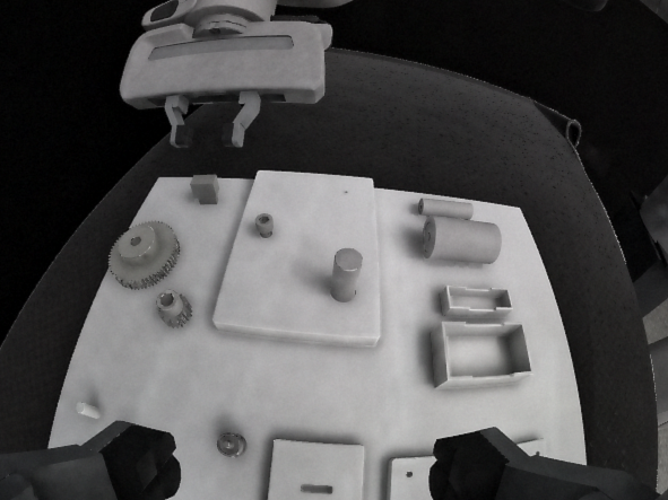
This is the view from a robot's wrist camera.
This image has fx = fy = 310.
Given the gripper's current pointing direction, how far ahead of the fingertips is the large grey gear seen at (x=133, y=252) (inches)? Say it as you would aloud. Answer: Six inches.
How far off is the small grey gear seen at (x=172, y=313) from the fingertips in each gripper direction (inches)? Say it as you would aloud. Answer: Four inches left, then one inch up, then five inches forward.
Left or right: which way must the jaws travel to line up with the dark grey stepped cylinder seen at (x=227, y=446)? Answer: Left.
Current distance from fingertips to the grey peg seen at (x=340, y=275) (inches)? Say it as you would aloud. Answer: Five inches.
Given the gripper's current pointing direction, how far ahead of the fingertips is the grey rectangular block seen at (x=207, y=184) (inches)? Say it as you would aloud. Answer: Seven inches.
Lateral offset direction of the thick grey cylinder seen at (x=442, y=240) relative to the TCP: left or right? Answer: Right.
Give me the side offset to the point at (x=77, y=421), measured from the fingertips. [inches] Say it as you would aloud. Answer: Six inches left.
Side of the grey rectangular block seen at (x=207, y=184) with respect to the end effector: left or right? Answer: Left.
